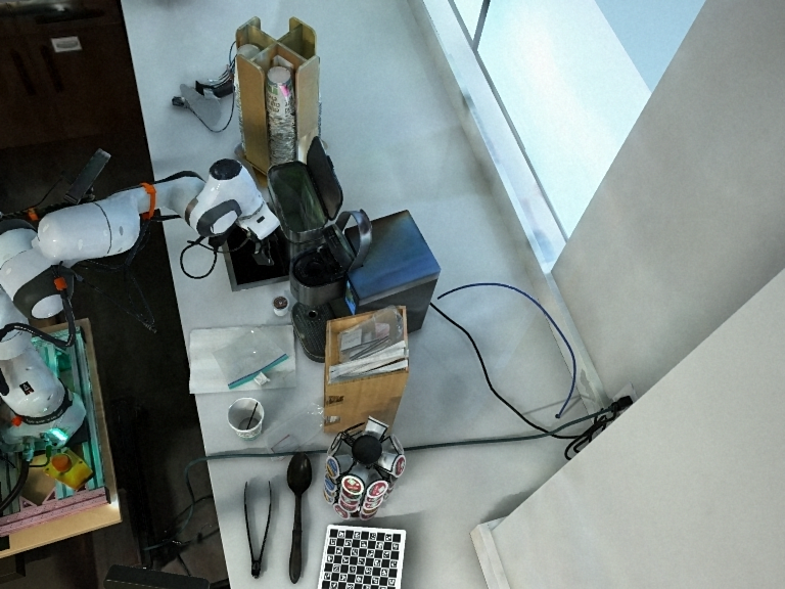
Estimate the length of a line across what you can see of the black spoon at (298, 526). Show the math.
Actual size ≈ 29.9 cm
Edges: (298, 451), (298, 578)
Apparent size = 578 - 451 = 127 px
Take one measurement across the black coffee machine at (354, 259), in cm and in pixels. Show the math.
Actual size ≈ 34.6 cm
Edges: (304, 249), (438, 278)
Apparent size = √((438 - 304)² + (278 - 249)²) = 137 px
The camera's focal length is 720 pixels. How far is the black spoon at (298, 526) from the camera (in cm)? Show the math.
Depth = focal length · actual size / apparent size = 720 · 29.9 / 127 = 169.5 cm
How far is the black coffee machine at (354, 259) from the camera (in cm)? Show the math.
Depth = focal length · actual size / apparent size = 720 · 34.6 / 137 = 181.8 cm
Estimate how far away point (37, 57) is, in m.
2.84
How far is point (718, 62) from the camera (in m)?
1.28
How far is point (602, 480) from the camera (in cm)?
109.0
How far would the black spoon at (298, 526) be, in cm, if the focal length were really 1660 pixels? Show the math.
Depth = focal length · actual size / apparent size = 1660 · 29.9 / 127 = 390.8 cm
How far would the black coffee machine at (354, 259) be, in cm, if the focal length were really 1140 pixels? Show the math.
Depth = focal length · actual size / apparent size = 1140 · 34.6 / 137 = 287.9 cm
